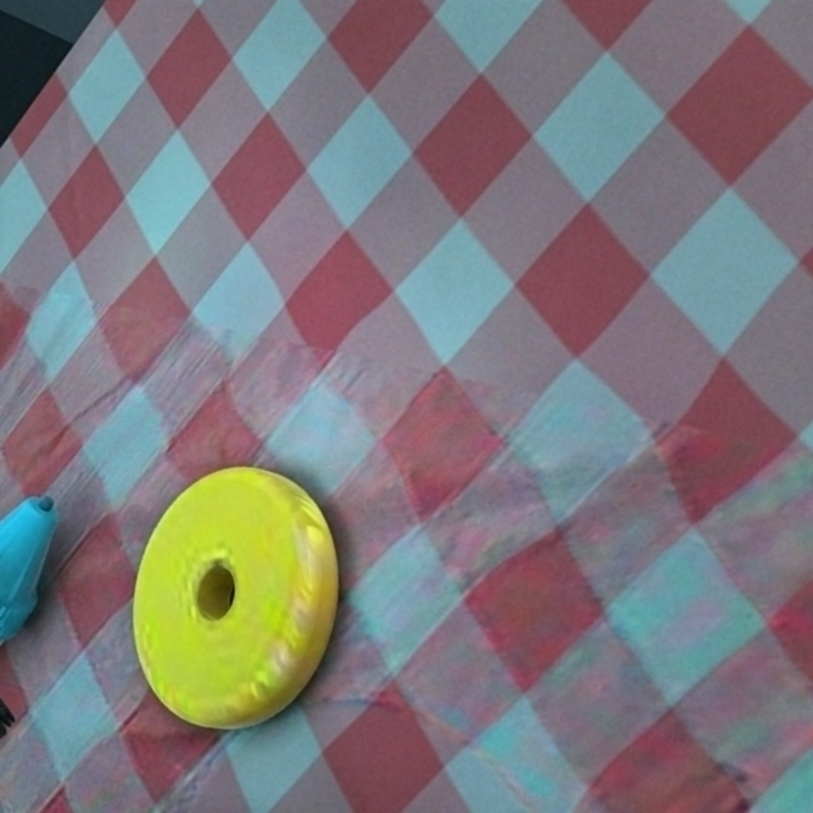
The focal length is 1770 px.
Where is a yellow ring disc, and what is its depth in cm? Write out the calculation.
Pixel: (282, 558)
Edge pixels: (204, 726), (267, 471)
Span in the image = sqrt((267 - 204)^2 + (726 - 471)^2) = 263 px
Real span ≈ 7.6 cm
Distance = focal length * real span / span in the image = 1770 * 7.6 / 263 = 51.1 cm
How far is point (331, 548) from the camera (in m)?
0.51
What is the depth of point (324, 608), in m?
0.50
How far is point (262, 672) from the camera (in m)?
0.50
